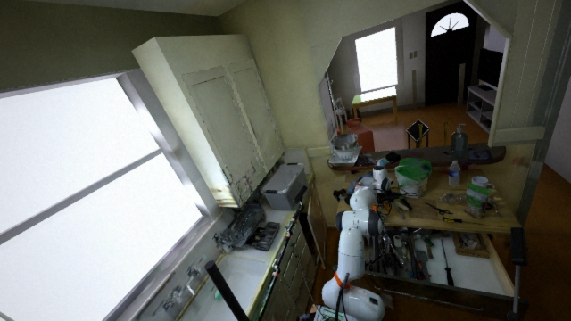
How much extra distance from the camera does the kitchen drawer at pixel (291, 269) have compared with the wall cupboard door at pixel (203, 86)? Tell me briefly.
My estimate is 0.36 metres.
How much extra distance from the camera does the point at (258, 63) have compared with the open drawer at pixel (490, 299)? Tell me briefly.
My estimate is 0.94 metres.
How much extra distance from the camera does the point at (275, 30) have compared with the point at (201, 243)? Tell me briefly.
My estimate is 0.22 metres.
How much extra distance from the camera does the point at (296, 233) have compared with the point at (453, 244)? Tell me briefly.
My estimate is 0.48 metres.
What's the depth to the point at (245, 134)? Tell me briefly.
I'd estimate 1.67 metres.
Length of the straight line joining the point at (275, 30) and the point at (245, 134)? Tell me briefly.
About 0.91 metres.
